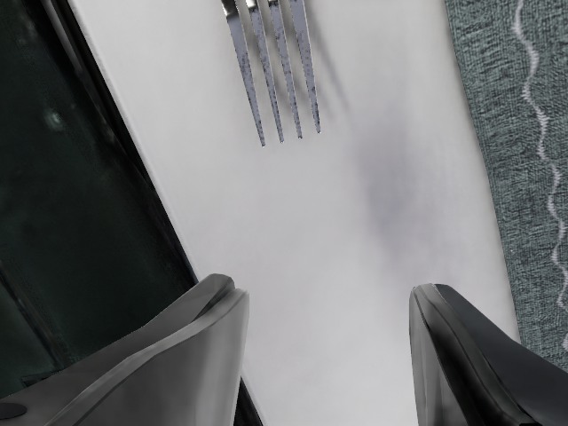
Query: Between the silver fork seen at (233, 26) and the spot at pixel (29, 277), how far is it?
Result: 14.5 cm
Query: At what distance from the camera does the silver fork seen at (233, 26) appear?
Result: 21.8 cm
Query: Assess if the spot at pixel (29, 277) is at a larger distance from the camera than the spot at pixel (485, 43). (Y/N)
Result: Y
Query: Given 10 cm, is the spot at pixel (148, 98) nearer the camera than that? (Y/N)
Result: N
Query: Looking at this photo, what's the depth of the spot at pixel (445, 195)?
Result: 24.9 cm
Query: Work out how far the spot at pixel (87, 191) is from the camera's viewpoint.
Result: 26.4 cm
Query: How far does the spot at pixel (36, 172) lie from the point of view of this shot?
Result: 26.1 cm
